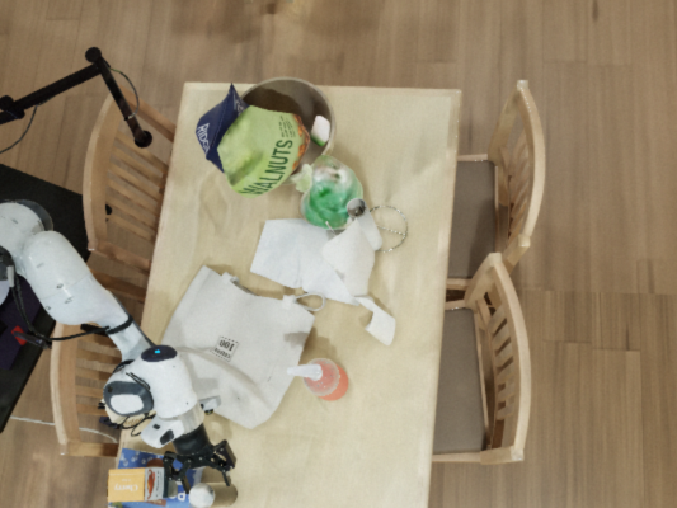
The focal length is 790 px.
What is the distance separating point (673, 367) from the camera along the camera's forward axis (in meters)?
2.471

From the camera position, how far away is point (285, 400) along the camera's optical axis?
189.6 cm

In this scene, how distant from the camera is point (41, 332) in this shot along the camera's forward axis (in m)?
2.014

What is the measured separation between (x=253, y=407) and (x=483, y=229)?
85.8cm

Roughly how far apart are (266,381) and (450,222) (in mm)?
589

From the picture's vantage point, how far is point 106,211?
2.070 m

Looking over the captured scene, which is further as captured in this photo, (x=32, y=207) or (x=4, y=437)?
(x=4, y=437)

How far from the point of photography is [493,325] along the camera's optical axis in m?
1.992

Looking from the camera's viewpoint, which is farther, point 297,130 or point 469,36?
point 469,36

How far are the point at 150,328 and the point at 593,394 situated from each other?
4.570ft

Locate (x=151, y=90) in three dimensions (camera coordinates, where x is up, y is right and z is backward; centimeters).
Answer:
(63.0, -72.0, -307.0)

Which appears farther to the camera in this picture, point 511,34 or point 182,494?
point 511,34

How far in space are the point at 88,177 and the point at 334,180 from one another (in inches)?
25.48

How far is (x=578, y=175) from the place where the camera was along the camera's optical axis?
268.7cm

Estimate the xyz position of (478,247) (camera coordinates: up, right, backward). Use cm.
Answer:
(2.0, 39.8, -225.0)

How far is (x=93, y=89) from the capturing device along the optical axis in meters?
3.118

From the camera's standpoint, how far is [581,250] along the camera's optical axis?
2.618 meters
